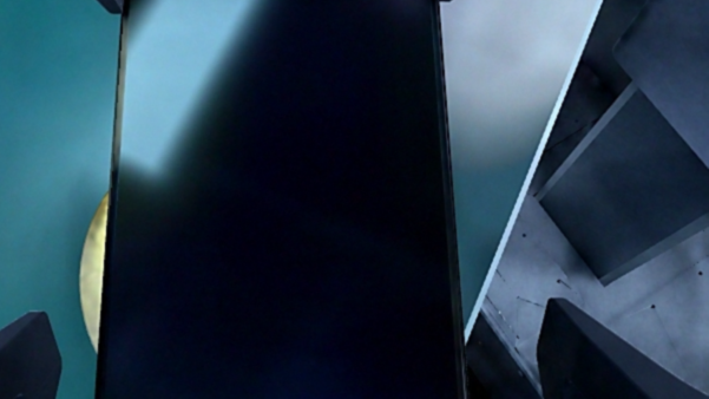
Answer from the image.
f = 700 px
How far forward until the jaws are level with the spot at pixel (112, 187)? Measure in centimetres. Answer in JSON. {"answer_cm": 2.7}
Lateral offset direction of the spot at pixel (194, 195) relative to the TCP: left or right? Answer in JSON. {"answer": "left"}
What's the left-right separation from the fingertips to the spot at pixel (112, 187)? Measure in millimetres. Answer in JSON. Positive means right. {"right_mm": -38}
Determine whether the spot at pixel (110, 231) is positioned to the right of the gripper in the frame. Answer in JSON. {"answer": false}
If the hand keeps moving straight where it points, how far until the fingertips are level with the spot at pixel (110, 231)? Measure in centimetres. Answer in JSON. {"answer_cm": 2.0}
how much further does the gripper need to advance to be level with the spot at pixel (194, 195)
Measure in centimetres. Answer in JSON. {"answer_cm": 2.6}
